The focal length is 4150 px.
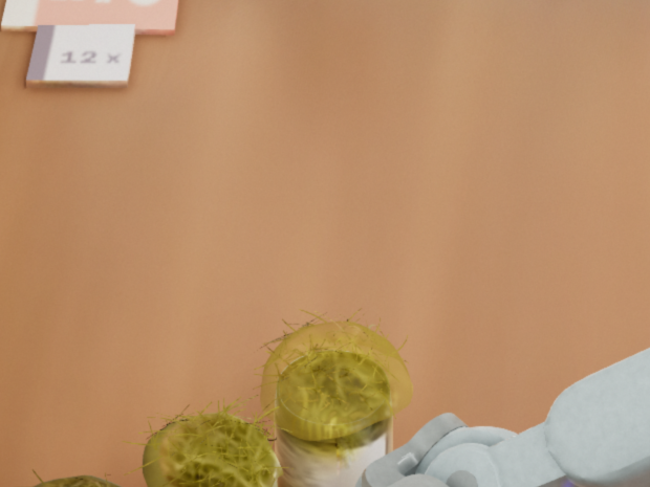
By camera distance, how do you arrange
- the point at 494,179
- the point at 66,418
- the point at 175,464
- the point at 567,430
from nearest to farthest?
the point at 567,430
the point at 175,464
the point at 66,418
the point at 494,179

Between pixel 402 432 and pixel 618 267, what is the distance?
252mm

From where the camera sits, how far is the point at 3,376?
3.13 m

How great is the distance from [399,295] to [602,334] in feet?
0.53

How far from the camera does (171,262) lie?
323.2 centimetres

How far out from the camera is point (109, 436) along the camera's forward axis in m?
3.08

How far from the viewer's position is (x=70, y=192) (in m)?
3.30

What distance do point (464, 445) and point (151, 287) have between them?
22.94 inches

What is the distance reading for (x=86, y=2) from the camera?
11.418 ft

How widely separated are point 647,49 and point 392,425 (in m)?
0.58

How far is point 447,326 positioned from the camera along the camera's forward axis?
3171mm

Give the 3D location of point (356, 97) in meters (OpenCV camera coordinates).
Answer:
(0.026, -0.119, 3.387)

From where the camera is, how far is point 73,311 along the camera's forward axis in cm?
318.9

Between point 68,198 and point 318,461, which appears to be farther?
point 68,198

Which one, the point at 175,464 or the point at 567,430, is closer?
the point at 567,430

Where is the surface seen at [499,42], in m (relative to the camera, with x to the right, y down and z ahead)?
(0.145, -0.167, 3.441)

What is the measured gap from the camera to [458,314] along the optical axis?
3181 millimetres

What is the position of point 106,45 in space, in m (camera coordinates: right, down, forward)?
(-0.181, -0.164, 3.432)

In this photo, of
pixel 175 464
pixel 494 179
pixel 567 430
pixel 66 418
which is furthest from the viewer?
pixel 494 179

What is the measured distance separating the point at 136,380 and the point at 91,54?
0.40 metres

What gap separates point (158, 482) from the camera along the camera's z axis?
2.88 metres

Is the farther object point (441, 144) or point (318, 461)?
point (441, 144)

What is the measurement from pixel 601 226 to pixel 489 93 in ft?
0.62
